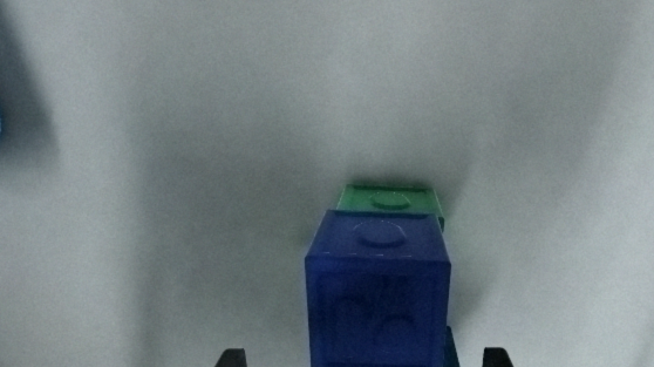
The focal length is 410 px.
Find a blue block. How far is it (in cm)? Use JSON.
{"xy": [382, 305], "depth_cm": 15.6}
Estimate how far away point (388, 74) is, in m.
0.23
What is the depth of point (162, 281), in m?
0.28
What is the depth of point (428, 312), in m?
0.16
